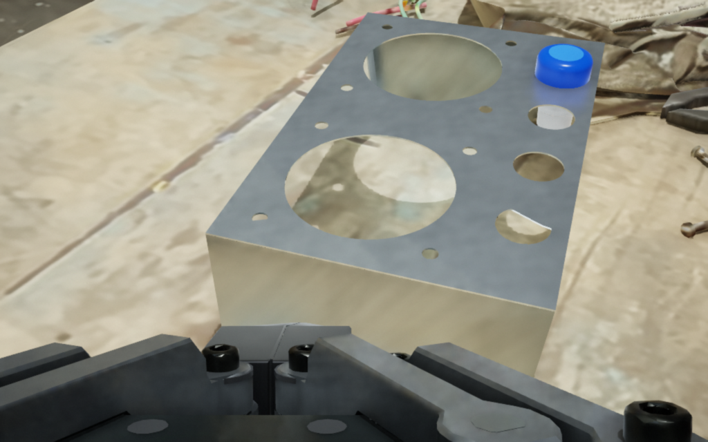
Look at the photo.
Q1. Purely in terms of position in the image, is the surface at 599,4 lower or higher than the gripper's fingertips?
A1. higher

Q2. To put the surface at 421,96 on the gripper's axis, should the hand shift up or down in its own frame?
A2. up

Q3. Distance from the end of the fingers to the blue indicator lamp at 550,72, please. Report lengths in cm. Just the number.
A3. 23.9

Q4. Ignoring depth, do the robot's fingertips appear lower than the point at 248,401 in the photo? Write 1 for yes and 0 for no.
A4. 0

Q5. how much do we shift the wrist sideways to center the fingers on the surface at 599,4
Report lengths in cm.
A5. right by 16.8

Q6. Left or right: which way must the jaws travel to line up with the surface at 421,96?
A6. right

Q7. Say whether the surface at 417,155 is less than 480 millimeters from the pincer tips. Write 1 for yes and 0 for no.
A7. 1

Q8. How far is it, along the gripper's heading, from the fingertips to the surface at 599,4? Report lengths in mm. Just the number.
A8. 311

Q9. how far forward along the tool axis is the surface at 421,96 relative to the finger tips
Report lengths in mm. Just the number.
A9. 299

